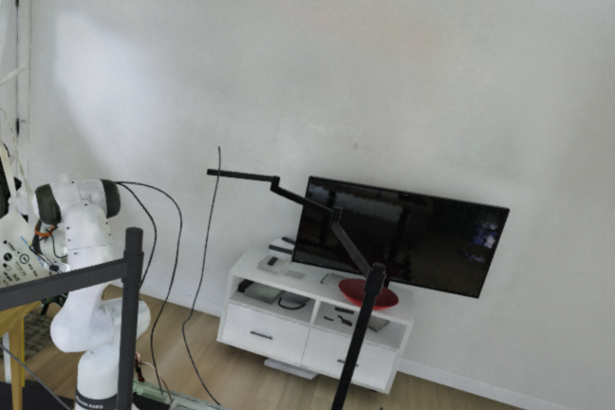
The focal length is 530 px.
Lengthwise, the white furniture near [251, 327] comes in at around 50 centimeters.
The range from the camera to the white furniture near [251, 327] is 316 centimeters.
